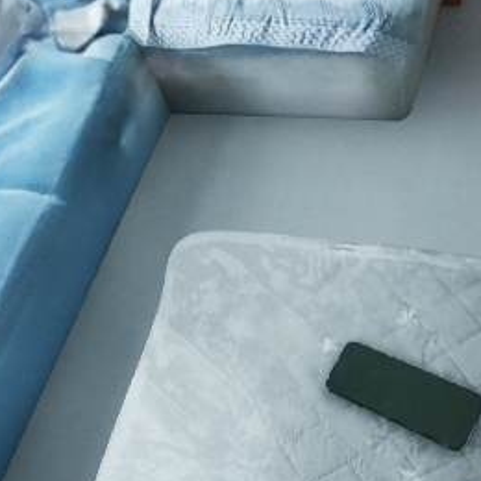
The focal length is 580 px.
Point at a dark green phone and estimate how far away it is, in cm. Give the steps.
Pixel: (402, 382)
Opposite edges: (336, 360), (473, 426)
Apparent size = sqrt((473 - 336)**2 + (426 - 360)**2) = 152 px
Real size ~ 15.6 cm
Depth = focal length * real size / apparent size = 580 * 15.6 / 152 = 59.5 cm
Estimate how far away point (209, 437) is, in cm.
68.0
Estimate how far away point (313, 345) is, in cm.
69.2
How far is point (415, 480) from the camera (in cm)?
59.5
